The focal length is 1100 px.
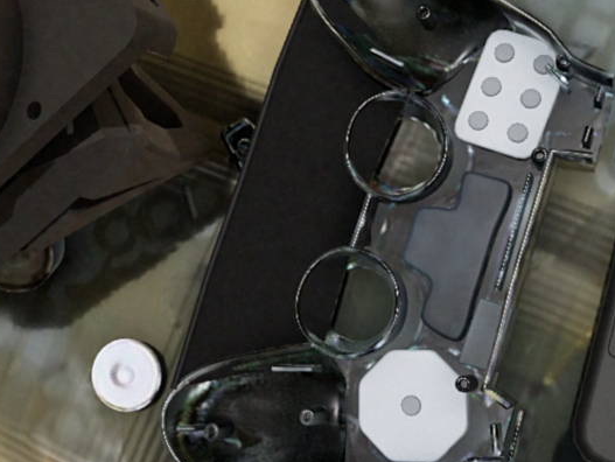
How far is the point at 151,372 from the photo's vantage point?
0.329 meters

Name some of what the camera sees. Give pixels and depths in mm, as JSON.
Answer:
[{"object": "opened black controller shell", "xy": [509, 89], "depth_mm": 304}]

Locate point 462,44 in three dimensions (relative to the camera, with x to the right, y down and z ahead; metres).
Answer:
(0.044, -0.053, 0.314)

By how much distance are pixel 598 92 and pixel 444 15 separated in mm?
48

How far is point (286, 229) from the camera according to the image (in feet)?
1.001

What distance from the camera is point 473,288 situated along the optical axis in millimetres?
301

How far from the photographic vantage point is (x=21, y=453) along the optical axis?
0.348 m

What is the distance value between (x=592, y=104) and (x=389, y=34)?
5.9 centimetres

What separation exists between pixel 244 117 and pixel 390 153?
0.048m

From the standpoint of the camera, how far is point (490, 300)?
305mm

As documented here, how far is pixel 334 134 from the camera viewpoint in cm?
30.7

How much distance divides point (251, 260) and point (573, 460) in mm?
97

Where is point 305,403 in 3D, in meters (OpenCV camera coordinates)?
(-0.001, 0.048, 0.314)

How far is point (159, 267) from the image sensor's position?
341 mm

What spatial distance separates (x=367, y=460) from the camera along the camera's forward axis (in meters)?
0.310
